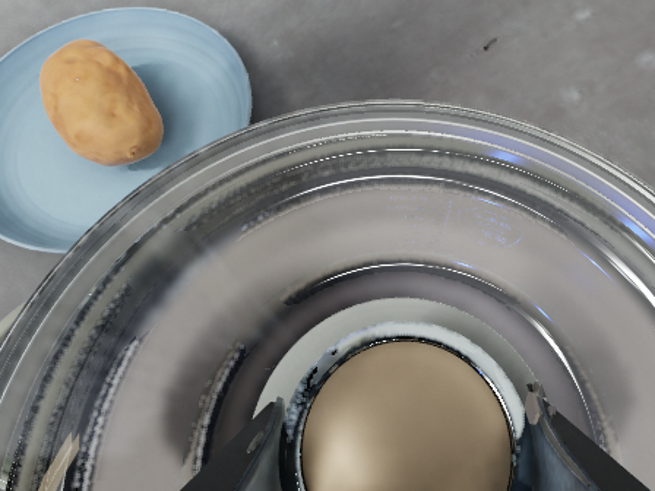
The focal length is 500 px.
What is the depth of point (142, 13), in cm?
37.5
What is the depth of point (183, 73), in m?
0.376
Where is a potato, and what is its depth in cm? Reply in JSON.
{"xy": [86, 113], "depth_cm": 29.9}
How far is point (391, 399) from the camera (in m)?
0.088
